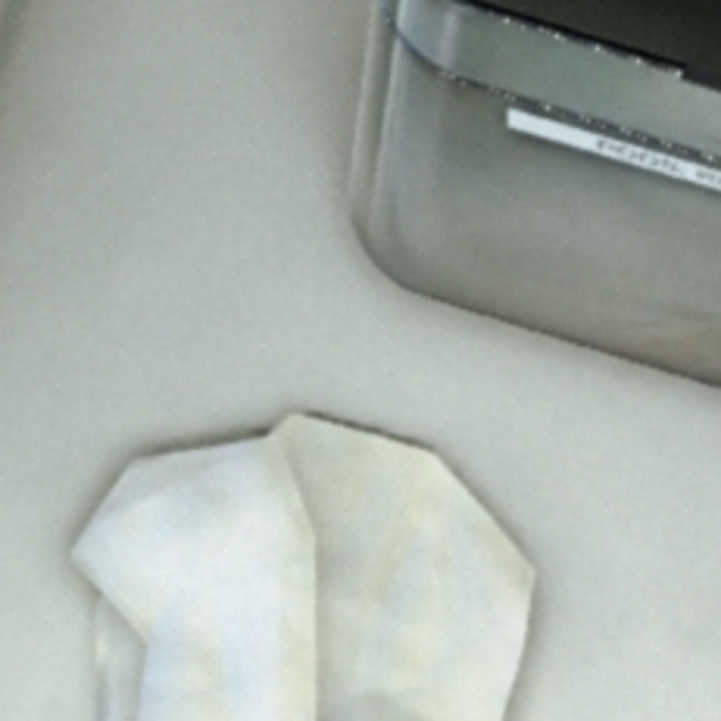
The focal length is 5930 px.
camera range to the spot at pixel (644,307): 1.87 m.
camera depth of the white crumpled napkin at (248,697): 1.84 m.
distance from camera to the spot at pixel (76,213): 1.92 m.
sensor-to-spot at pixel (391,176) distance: 1.85 m.
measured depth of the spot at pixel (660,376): 1.91 m.
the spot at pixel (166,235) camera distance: 1.92 m.
